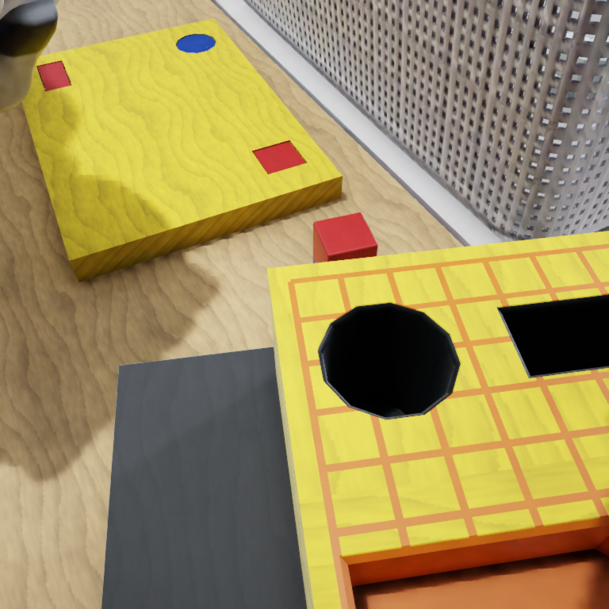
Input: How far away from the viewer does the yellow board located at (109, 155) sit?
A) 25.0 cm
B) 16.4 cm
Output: A)
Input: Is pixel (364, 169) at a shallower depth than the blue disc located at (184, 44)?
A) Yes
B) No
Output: A)
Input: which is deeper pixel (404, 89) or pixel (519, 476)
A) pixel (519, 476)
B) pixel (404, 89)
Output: B)
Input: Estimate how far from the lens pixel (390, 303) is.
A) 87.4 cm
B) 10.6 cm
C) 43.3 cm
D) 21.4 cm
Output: B)
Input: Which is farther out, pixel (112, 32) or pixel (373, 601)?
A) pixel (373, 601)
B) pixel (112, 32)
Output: B)
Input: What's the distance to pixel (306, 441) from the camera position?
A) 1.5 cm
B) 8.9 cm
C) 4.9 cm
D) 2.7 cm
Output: B)
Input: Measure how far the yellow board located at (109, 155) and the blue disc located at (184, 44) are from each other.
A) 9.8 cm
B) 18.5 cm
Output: A)
